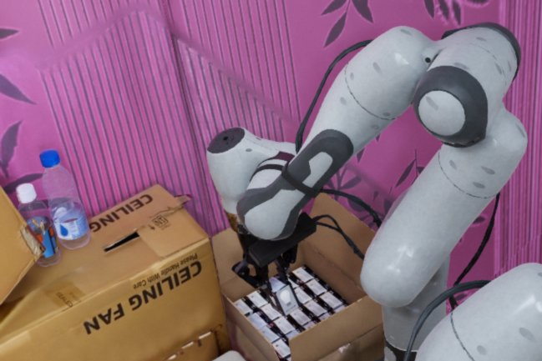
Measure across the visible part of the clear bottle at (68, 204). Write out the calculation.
True size: about 5.6 cm
Edges: (49, 210), (80, 201)
Size in the image = sqrt((80 - 49)^2 + (210 - 201)^2) = 32 px
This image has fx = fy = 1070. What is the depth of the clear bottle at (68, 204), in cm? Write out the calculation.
Depth = focal length * true size / size in the image = 1070 * 5.6 / 32 = 187.2 cm
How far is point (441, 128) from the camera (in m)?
1.452
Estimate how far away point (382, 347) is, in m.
2.151
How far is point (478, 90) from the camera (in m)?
1.427
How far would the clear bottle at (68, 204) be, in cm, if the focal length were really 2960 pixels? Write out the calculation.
Depth = focal length * true size / size in the image = 2960 * 5.6 / 32 = 518.0 cm
